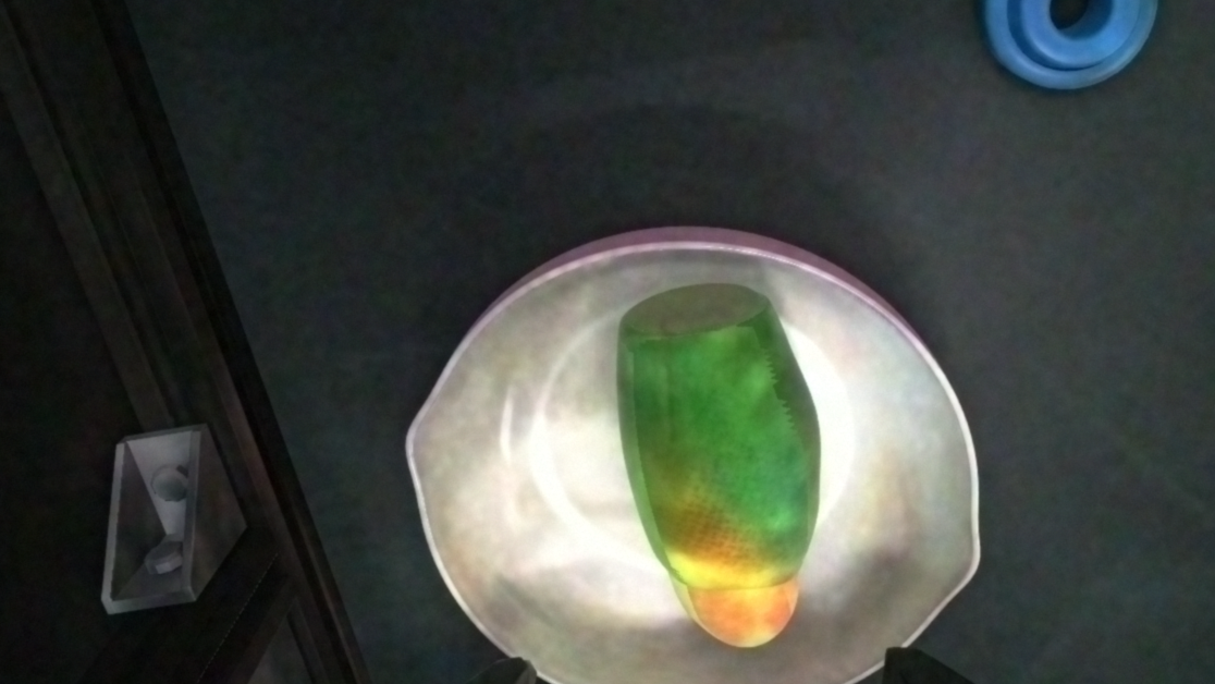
Query: Length of the green yellow food (longest side)?
Result: close to 8.0 centimetres
Query: Tell me how wide the green yellow food is.
Result: Somewhere near 4.0 centimetres.
Query: Let me know the depth of the green yellow food.
Result: 21.1 centimetres, roughly.
